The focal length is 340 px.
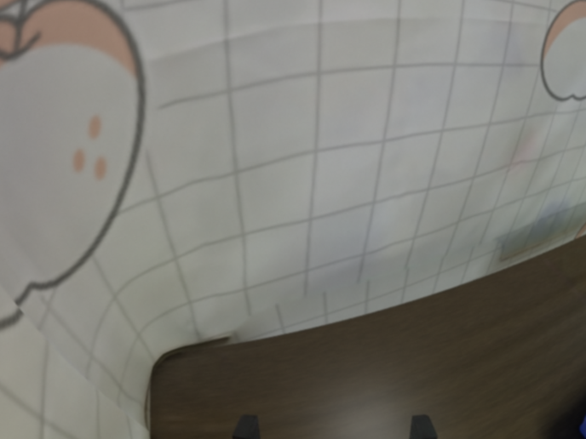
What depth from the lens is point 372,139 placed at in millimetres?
296

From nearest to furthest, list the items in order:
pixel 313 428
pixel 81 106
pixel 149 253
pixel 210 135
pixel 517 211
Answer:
pixel 81 106
pixel 210 135
pixel 149 253
pixel 313 428
pixel 517 211

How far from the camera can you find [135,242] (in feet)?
0.84

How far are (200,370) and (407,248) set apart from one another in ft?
0.96

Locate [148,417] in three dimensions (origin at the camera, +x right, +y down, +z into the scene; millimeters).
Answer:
(-176, 233, 330)

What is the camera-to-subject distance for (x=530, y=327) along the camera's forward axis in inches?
13.15

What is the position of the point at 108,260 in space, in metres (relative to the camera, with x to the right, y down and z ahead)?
(-0.150, 0.035, 0.246)

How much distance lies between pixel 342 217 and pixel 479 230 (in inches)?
9.42

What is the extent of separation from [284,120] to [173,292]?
7.68 inches

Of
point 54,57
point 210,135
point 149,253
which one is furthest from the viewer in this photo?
point 149,253

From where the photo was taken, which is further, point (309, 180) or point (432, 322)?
point (432, 322)

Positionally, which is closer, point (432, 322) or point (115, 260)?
point (115, 260)

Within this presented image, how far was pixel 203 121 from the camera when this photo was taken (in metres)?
0.23

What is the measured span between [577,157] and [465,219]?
26.3cm

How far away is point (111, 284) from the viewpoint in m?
0.26

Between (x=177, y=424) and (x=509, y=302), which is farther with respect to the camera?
(x=509, y=302)

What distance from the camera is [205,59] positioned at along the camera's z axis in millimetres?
208

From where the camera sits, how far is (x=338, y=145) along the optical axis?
0.29 m

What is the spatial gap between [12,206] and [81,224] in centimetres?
5.5

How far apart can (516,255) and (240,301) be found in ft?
1.60

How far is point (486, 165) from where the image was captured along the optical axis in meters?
0.36

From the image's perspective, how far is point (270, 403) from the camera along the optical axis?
1.053 ft

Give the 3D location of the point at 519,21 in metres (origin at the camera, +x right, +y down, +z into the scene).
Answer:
(0.231, -0.205, 0.250)
